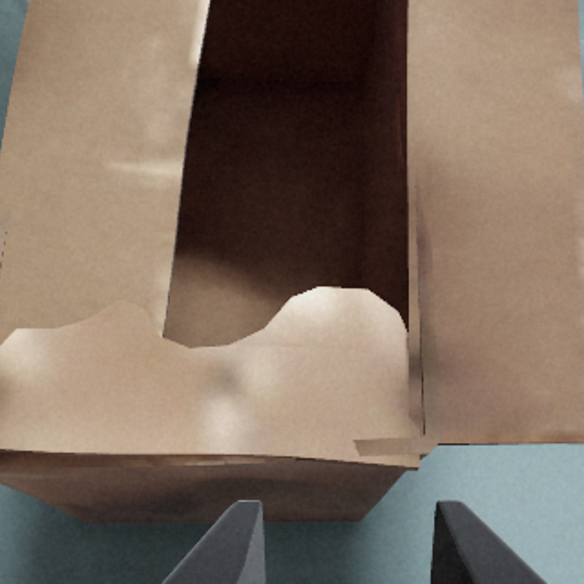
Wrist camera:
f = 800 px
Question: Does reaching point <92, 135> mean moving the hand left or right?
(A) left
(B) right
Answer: A

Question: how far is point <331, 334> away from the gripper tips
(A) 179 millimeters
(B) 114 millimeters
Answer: B

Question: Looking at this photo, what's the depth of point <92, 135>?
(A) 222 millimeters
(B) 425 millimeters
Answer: A

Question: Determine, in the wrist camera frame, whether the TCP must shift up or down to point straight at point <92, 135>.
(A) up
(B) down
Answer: A

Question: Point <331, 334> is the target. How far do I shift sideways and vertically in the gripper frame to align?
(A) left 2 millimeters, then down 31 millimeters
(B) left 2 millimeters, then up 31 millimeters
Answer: A

